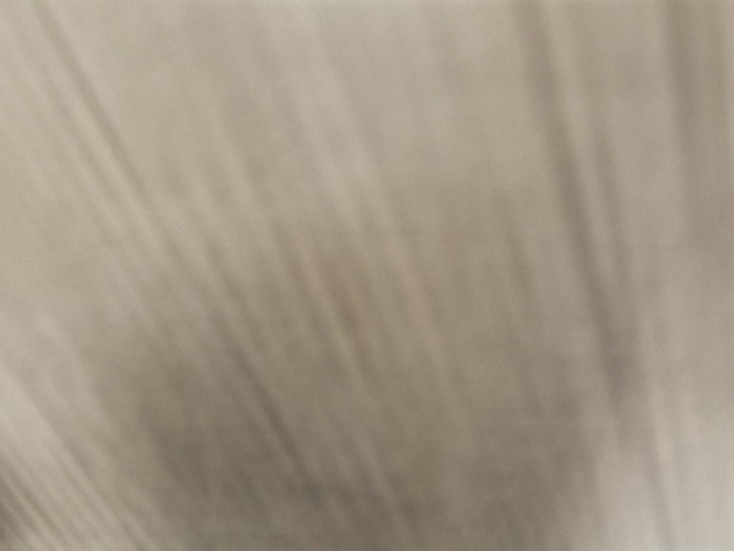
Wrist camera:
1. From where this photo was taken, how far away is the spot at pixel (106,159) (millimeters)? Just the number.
96
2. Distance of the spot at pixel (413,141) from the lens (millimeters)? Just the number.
95
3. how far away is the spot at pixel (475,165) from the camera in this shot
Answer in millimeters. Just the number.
97
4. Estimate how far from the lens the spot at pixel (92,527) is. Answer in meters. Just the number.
0.133
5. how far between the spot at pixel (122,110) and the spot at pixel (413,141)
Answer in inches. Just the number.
1.7
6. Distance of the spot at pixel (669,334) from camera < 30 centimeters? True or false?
true
